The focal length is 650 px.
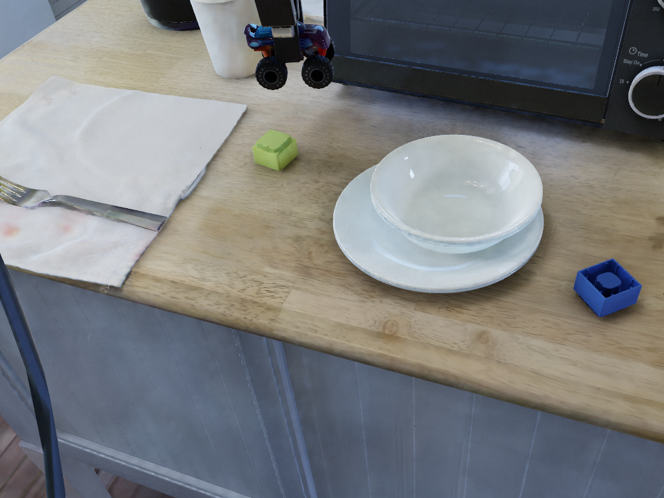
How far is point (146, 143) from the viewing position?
2.251 feet

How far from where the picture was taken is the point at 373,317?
49.3 cm

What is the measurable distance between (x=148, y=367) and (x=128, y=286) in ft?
0.644

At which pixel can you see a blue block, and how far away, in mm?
(602, 278), 472 mm

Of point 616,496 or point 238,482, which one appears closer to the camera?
point 616,496

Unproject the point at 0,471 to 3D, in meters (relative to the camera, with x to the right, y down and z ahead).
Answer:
(-0.733, 0.491, 1.440)

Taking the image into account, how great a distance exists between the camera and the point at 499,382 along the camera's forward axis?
0.447 m

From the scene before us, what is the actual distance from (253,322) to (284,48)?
23.0 centimetres

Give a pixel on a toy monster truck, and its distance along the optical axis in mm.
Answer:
[316,45], 554 mm

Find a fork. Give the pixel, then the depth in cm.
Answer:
(95, 207), 60.3 cm

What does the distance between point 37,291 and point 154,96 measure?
256 mm

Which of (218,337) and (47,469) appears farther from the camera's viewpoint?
(218,337)

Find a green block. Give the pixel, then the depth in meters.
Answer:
(273,146), 0.626 meters

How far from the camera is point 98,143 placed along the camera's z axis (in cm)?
69.4

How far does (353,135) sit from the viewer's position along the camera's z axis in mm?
671

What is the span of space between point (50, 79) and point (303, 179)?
388 mm

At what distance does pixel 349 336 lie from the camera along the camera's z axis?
1.588 ft

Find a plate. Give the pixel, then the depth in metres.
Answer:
(436, 290), 0.483 metres

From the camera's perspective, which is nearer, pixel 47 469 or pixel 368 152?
pixel 47 469

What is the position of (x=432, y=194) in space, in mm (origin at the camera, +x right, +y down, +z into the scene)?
(88, -48, 570)

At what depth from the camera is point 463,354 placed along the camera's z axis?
0.461 m

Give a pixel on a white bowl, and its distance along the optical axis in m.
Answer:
(495, 180), 0.561 m

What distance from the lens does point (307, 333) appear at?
1.617 ft
